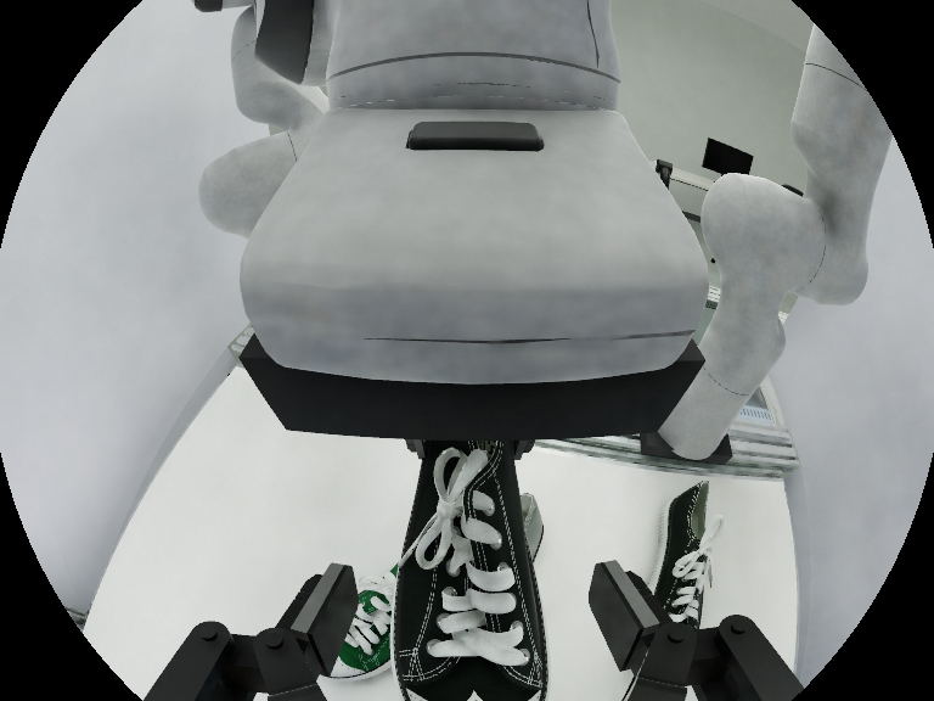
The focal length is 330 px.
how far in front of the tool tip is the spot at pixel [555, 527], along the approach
27.3 centimeters
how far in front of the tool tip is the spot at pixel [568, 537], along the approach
26.2 centimeters
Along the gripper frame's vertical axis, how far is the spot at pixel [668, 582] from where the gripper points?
Down: 19.3 centimeters
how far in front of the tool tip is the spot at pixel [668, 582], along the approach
16.6 centimeters
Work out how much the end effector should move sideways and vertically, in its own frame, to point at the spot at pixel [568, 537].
Right: 12.8 centimeters and down: 16.2 centimeters
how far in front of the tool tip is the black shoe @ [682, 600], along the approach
13.0 centimeters
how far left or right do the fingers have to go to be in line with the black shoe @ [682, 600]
Right: 23.6 centimeters
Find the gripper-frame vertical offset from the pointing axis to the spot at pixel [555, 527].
Down: 15.2 centimeters
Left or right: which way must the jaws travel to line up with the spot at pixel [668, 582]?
Right
